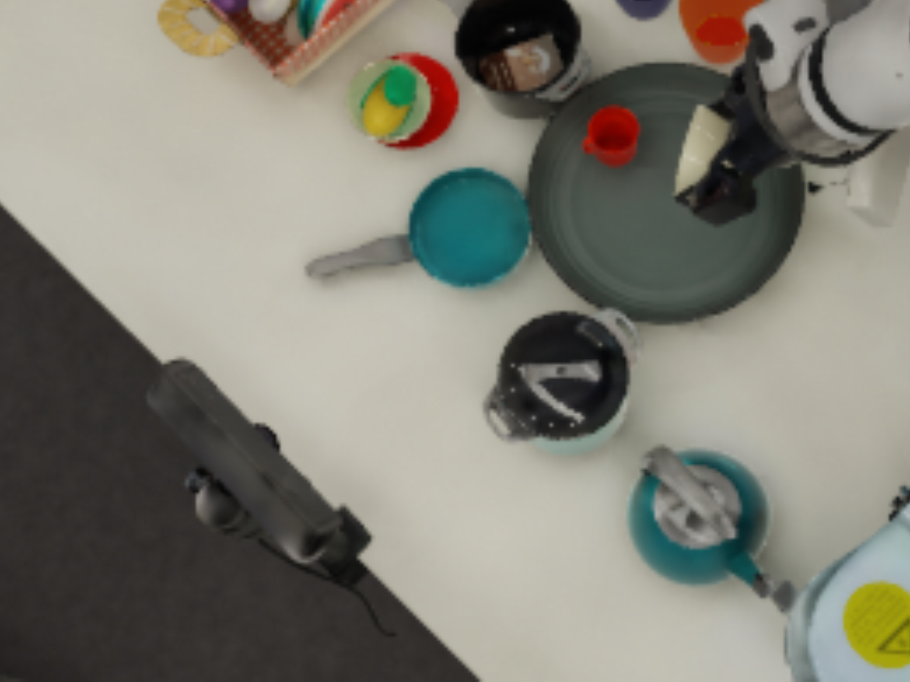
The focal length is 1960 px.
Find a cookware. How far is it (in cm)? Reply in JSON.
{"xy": [558, 361], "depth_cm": 167.3}
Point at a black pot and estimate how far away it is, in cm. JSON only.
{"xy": [526, 12], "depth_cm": 185.4}
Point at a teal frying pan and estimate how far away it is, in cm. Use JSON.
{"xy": [467, 236], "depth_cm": 181.0}
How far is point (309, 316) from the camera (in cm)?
180.7
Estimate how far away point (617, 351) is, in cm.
167.7
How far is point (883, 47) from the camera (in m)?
1.375
